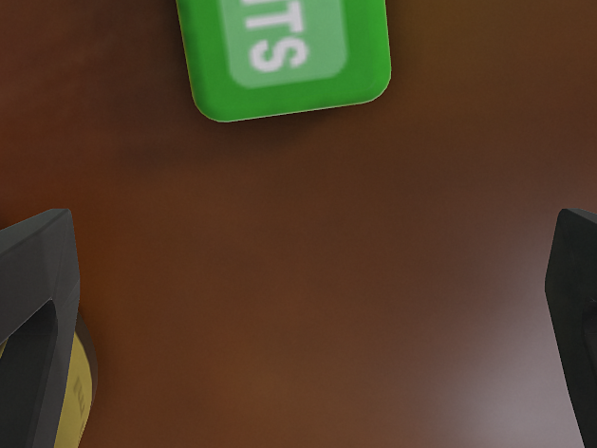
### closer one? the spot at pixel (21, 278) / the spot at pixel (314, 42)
the spot at pixel (21, 278)

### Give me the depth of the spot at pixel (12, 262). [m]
0.096 metres

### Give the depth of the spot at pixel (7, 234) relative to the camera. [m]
0.102 metres

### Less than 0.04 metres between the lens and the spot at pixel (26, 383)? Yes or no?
no

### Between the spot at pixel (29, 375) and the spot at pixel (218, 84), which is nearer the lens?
the spot at pixel (29, 375)

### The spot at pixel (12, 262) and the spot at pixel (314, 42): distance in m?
0.124 metres

